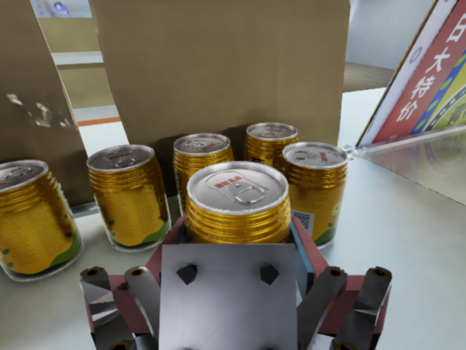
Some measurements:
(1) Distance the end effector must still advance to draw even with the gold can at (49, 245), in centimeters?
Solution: 3.3 cm.
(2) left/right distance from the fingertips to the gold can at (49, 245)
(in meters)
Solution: 0.163 m left.
